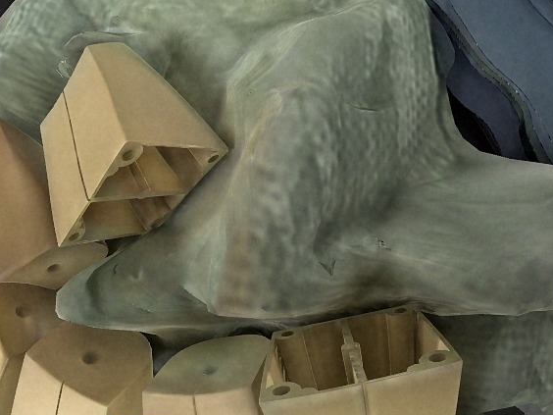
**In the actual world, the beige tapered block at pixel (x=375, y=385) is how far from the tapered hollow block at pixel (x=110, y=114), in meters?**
about 0.110 m

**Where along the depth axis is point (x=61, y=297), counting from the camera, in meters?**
about 0.110 m

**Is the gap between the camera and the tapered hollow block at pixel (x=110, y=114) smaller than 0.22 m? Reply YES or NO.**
YES

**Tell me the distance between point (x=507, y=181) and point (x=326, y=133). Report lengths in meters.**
about 0.053 m

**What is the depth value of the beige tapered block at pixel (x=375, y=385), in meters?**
about 0.090 m

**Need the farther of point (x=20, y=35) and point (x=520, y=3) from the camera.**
point (x=20, y=35)

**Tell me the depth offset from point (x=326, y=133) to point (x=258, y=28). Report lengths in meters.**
about 0.057 m

